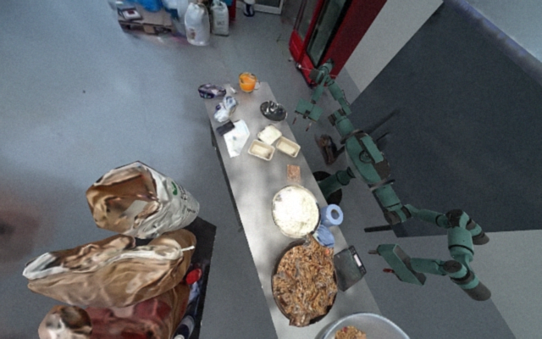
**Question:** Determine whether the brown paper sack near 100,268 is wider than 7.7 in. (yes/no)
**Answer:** Yes

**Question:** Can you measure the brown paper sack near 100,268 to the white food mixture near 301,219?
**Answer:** Approximately 34.8 in

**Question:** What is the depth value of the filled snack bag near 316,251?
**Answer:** Approximately 31.8 in

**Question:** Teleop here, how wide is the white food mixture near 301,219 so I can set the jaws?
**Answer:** Approximately 11.5 in

